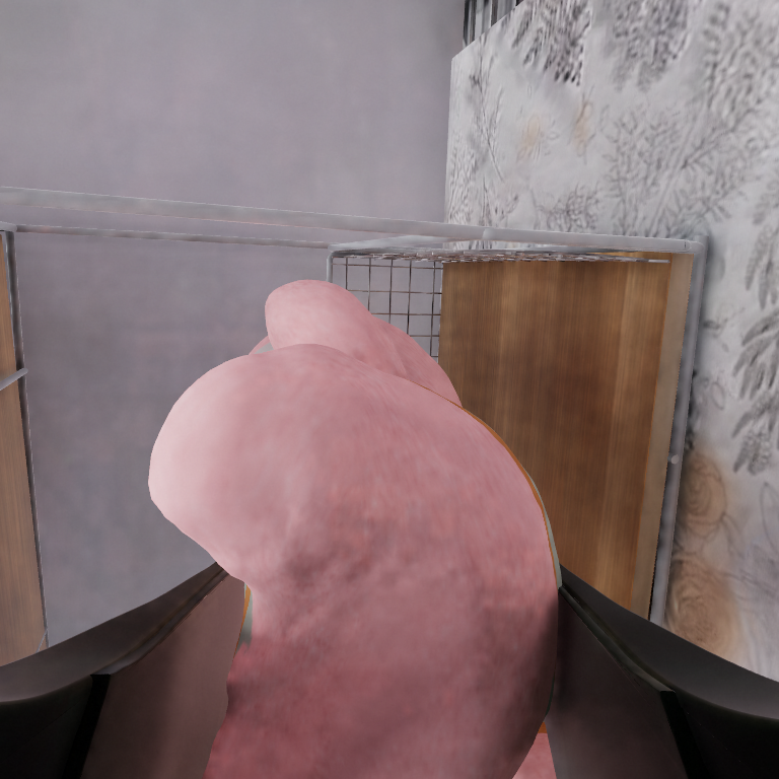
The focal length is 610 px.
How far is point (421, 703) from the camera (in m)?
0.10
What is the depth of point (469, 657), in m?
0.10
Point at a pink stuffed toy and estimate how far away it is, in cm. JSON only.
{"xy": [327, 502], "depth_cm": 9.1}
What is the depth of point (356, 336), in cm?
15.3
